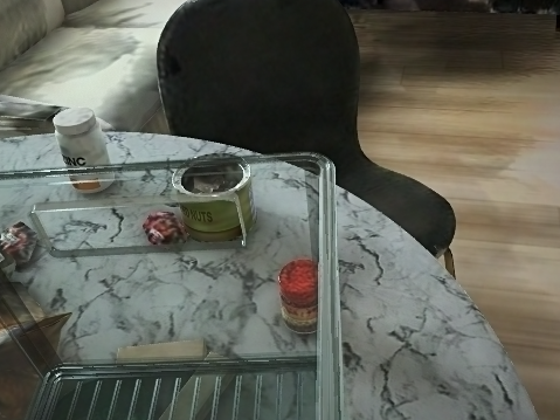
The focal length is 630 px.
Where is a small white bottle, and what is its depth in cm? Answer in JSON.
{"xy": [85, 130], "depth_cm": 72.6}
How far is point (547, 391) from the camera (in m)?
1.383
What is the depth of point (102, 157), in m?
0.756
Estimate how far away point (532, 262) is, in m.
1.705
